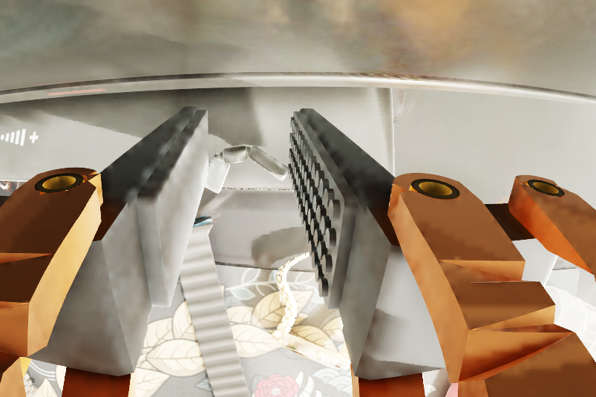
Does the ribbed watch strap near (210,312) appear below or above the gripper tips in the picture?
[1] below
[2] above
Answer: [1] below
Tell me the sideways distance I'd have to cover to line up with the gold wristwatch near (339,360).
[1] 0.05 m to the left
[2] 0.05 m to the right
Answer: [2] 0.05 m to the right
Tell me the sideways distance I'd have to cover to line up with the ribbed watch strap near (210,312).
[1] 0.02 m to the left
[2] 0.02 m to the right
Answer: [1] 0.02 m to the left
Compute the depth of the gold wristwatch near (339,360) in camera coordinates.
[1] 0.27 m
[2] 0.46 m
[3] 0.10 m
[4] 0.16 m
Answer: [4] 0.16 m
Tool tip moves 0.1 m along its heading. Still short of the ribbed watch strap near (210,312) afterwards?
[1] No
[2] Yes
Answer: [1] No
